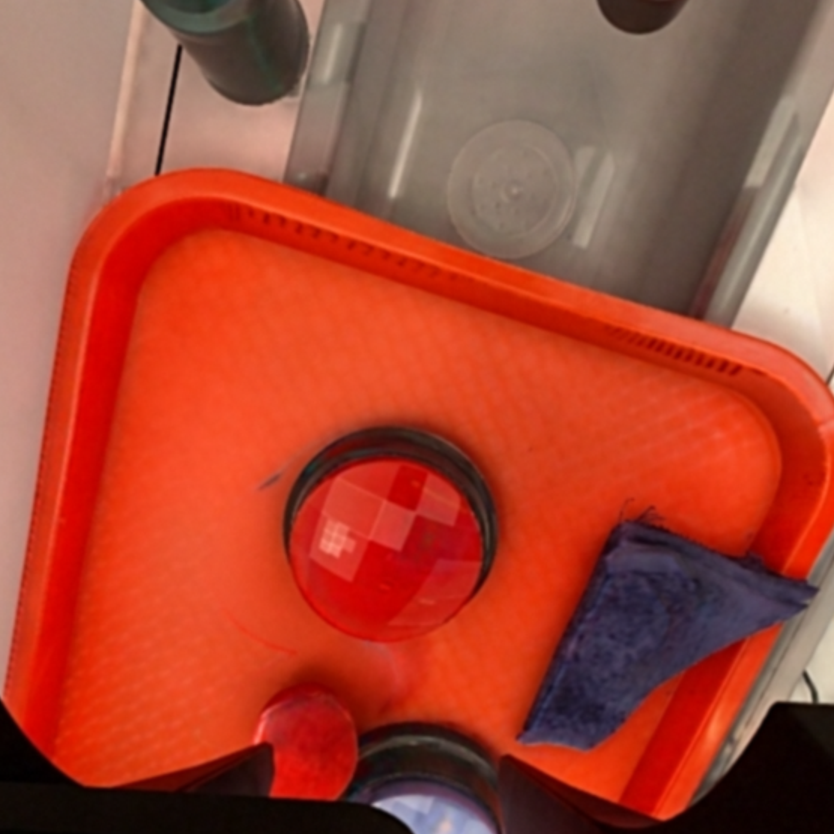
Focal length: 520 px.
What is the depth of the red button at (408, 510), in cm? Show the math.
True span ≈ 8.2 cm
Opposite edges: (311, 608), (464, 455)
Span in the image = sqrt((464 - 311)^2 + (608 - 455)^2) = 216 px
Distance = focal length * true span / span in the image = 520 * 8.2 / 216 = 19.7 cm
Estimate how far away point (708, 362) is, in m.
0.190
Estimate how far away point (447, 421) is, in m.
0.208
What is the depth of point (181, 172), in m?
0.182
